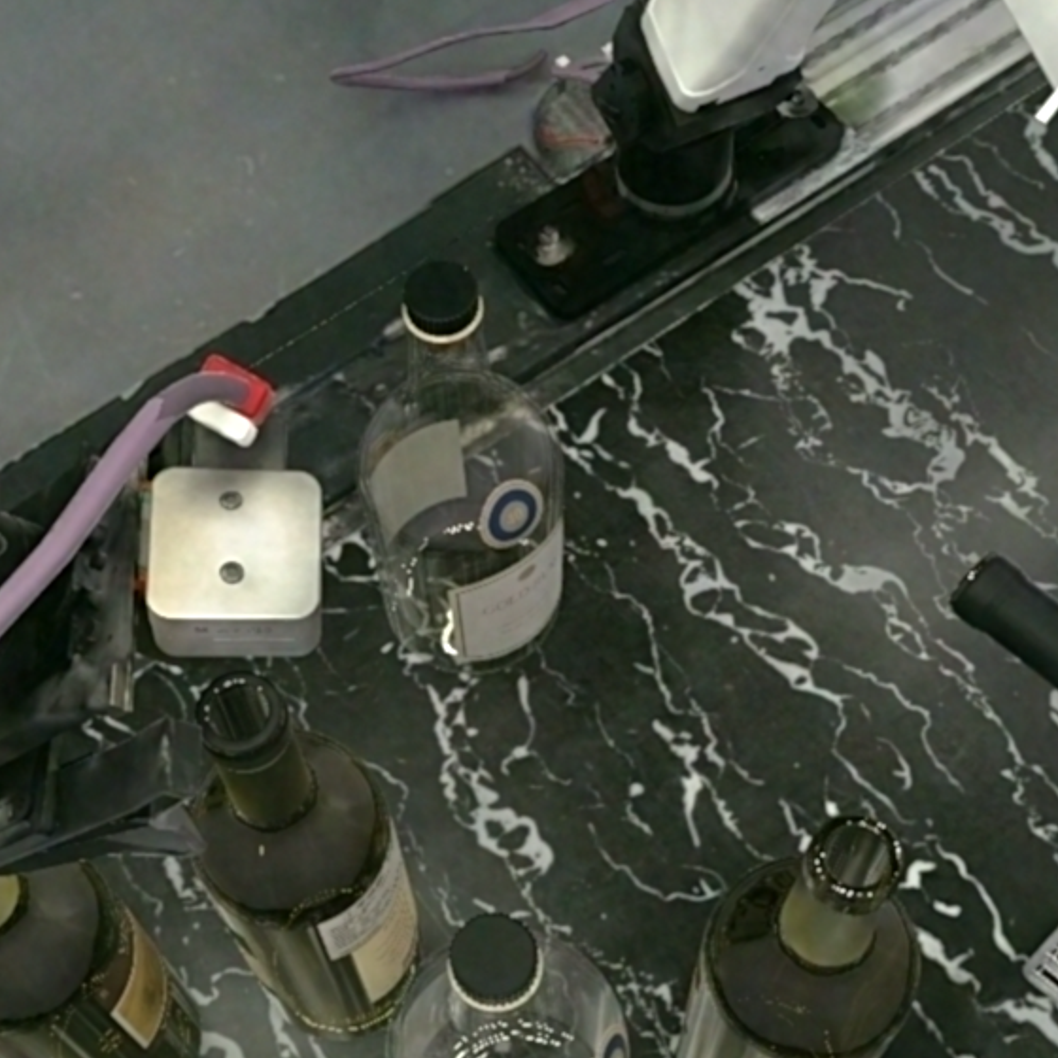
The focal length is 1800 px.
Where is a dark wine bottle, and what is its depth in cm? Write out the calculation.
Position in the image: (339, 898)
Edge pixels: (209, 898), (388, 808)
Apparent span = √((388 - 209)² + (898 - 808)²) = 200 px
Physical span ≈ 7.2 cm
Distance from the camera = focal length · physical span / apparent span = 1800 · 7.2 / 200 = 64.8 cm
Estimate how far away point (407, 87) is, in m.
1.01
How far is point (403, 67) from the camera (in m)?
1.05
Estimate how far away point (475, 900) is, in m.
0.83
